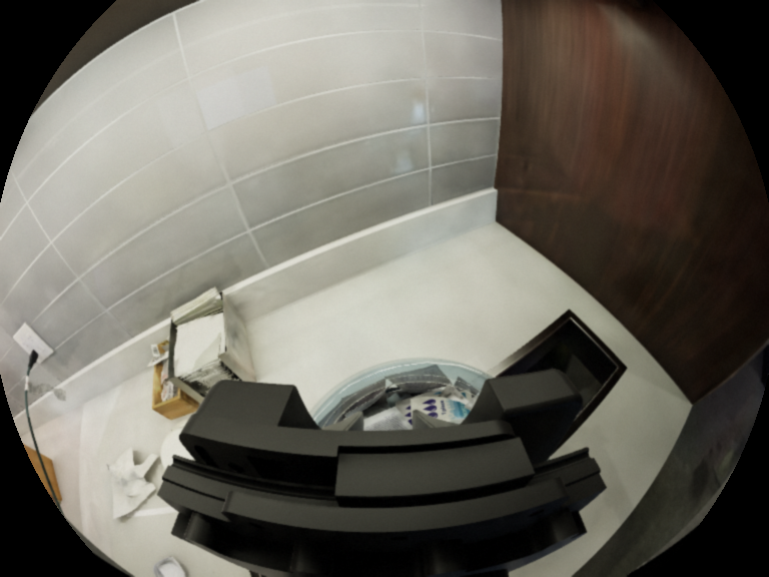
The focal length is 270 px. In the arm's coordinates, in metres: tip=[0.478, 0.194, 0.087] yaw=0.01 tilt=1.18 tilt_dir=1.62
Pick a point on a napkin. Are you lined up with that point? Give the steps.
Napkin: pixel (185, 353)
Where the gripper would land if lowered vertically: (396, 439)
Error right in the picture ≈ -0.387 m
Error up in the picture ≈ 0.151 m
Picture right, in the arm's axes = (cos(yaw), sin(yaw)) = (cos(0.01), sin(0.01)) = (1.000, 0.010)
Picture up, in the arm's axes = (-sin(yaw), cos(yaw)) = (-0.010, 1.000)
Move = error right × picture right + error up × picture up = -0.387 × (1.000, 0.010) + 0.151 × (-0.010, 1.000) = (-0.389, 0.147) m
New position = tip + move = (0.478, 0.194) + (-0.389, 0.147) = (0.089, 0.341) m
Length of the move = √((-0.389)² + 0.147²) = 0.416 m
Lined up (within 0.02 m)? 0.416 ≥ 0.02, so no
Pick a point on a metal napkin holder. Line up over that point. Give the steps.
Metal napkin holder: pixel (244, 369)
Where the gripper would land if lowered vertically: (396, 439)
Error right in the picture ≈ -0.277 m
Error up in the picture ≈ 0.151 m
Picture right, in the arm's axes = (cos(yaw), sin(yaw)) = (cos(0.01), sin(0.01)) = (1.000, 0.010)
Picture up, in the arm's axes = (-sin(yaw), cos(yaw)) = (-0.010, 1.000)
Move = error right × picture right + error up × picture up = -0.277 × (1.000, 0.010) + 0.151 × (-0.010, 1.000) = (-0.279, 0.148) m
New position = tip + move = (0.478, 0.194) + (-0.279, 0.148) = (0.199, 0.342) m
Length of the move = √((-0.279)² + 0.148²) = 0.316 m
Lined up before the move (within 0.02 m)? 0.316 ≥ 0.02, so no
